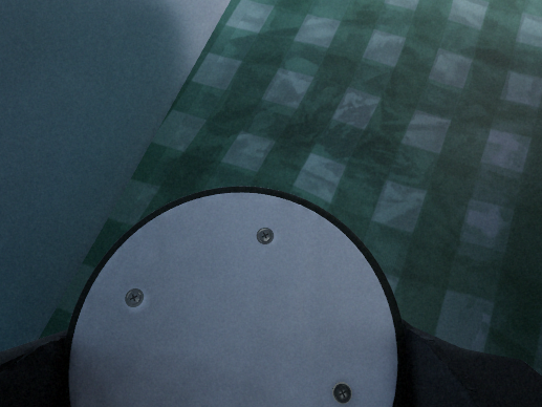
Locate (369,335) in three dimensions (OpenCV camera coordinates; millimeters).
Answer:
(18, 24, 67)

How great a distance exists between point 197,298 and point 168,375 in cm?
1.4

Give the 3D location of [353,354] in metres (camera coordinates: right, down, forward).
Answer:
(0.015, 0.027, 0.066)

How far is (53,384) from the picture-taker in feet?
0.216

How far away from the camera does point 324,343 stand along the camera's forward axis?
0.067 m

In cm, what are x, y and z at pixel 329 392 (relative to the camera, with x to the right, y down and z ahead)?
(1.0, 3.3, 6.4)

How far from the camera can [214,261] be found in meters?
0.073

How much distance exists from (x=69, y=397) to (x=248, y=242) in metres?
0.040

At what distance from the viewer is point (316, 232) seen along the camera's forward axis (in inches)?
2.93

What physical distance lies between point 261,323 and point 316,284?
0.49 inches

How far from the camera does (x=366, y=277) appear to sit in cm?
7.1

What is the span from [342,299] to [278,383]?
0.018m

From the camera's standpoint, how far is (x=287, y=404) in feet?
0.210

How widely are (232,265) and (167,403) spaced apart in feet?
0.084

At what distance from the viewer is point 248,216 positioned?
0.249ft

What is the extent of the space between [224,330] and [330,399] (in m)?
0.022

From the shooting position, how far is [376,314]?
6.9cm

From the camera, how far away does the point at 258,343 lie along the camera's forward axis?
2.66 inches
